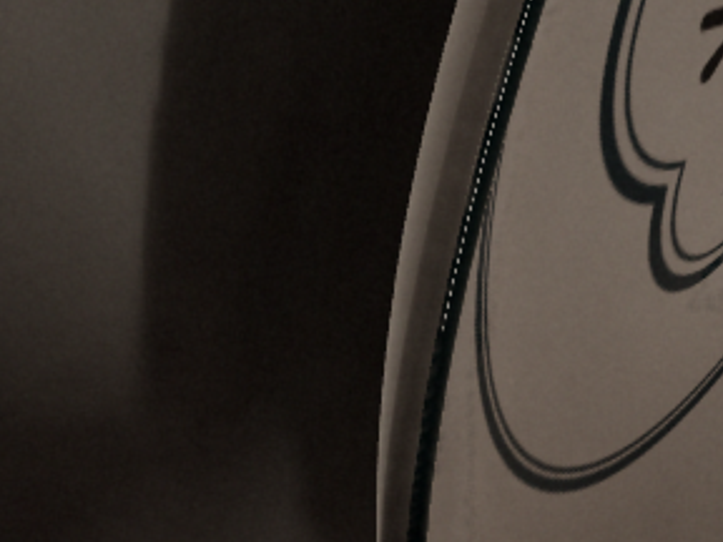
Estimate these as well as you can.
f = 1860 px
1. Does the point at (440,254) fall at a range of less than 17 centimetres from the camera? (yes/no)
Yes
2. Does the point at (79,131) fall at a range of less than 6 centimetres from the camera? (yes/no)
No
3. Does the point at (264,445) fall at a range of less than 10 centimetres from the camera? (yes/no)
No
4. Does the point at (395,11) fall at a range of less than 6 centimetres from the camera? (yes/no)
No
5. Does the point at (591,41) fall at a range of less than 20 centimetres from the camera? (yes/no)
Yes
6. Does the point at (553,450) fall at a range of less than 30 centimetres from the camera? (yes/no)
Yes
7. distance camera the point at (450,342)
Its depth is about 11.3 centimetres.
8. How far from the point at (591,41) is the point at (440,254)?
Roughly 4.7 centimetres.
